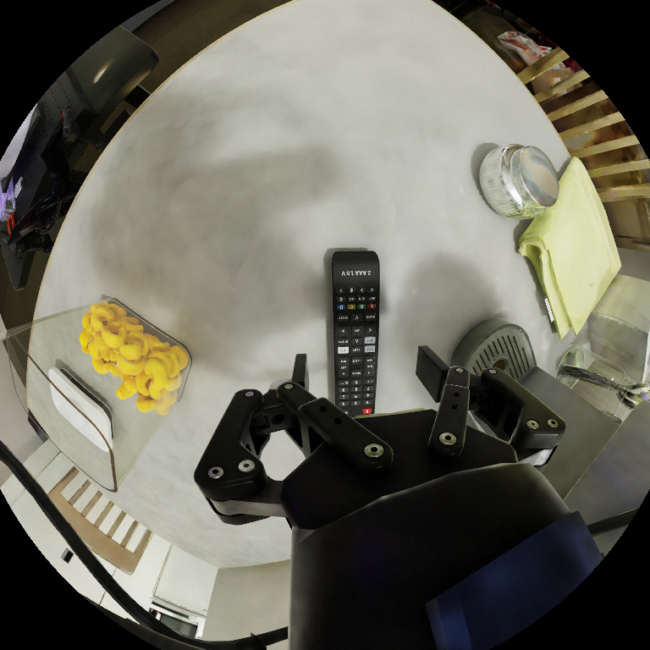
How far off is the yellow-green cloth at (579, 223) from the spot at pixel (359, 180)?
0.287 m
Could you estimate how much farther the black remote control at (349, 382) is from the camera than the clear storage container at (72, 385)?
0.130 m
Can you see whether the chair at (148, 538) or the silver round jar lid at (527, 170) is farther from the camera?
the chair
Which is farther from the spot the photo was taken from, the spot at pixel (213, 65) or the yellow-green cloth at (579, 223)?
the yellow-green cloth at (579, 223)
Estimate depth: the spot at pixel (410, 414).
0.093 m
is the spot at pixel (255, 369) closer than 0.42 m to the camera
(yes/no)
yes
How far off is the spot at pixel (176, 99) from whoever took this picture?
0.165 m
